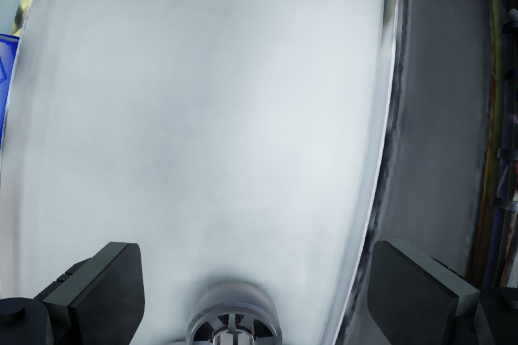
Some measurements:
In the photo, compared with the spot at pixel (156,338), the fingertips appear higher.
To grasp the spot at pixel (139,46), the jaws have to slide left.
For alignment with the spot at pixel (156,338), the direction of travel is left.
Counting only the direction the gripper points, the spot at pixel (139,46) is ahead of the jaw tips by 0.050 m.
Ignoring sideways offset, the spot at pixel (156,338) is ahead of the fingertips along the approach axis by 0.047 m.
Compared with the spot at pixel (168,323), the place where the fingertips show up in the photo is higher.
